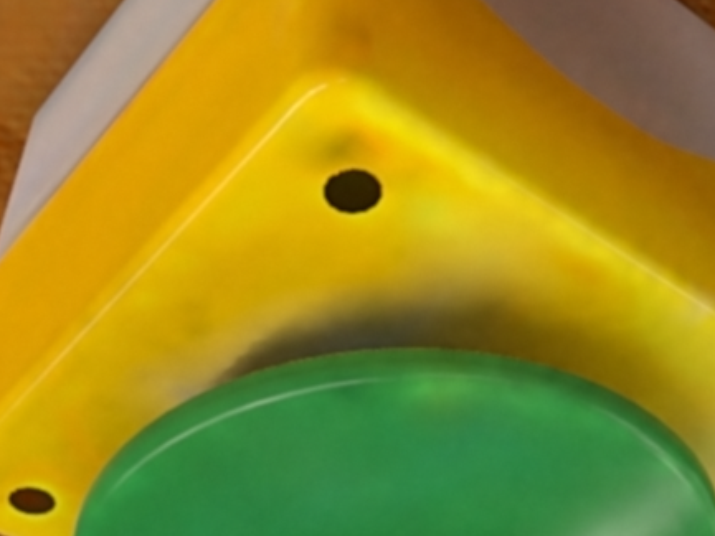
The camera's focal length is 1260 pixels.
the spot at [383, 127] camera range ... 0.098 metres
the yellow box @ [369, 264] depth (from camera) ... 0.109 metres
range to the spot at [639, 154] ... 0.123 metres
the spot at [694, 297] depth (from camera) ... 0.113 metres
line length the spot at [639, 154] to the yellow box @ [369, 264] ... 0.032 metres
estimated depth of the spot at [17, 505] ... 0.132 metres
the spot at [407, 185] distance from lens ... 0.103 metres
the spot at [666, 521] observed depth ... 0.108 metres
